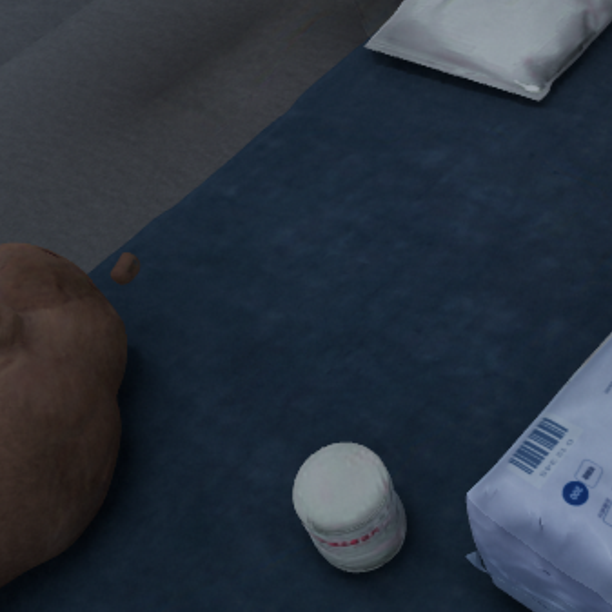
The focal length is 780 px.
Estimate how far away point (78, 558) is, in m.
0.471
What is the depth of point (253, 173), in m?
0.653
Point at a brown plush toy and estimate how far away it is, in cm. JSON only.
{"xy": [9, 409], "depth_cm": 41.8}
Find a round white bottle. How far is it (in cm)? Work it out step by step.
Position in the image: (342, 556)
Edge pixels: (321, 553), (406, 523)
Size in pixels = √((406 − 321)² + (553 − 523)²) = 90 px
Real size ≈ 4.8 cm
Depth = focal length × real size ÷ size in pixels = 780 × 4.8 ÷ 90 = 41.6 cm
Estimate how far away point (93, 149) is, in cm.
210.3
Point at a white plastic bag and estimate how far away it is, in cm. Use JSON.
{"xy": [496, 22], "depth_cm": 65.0}
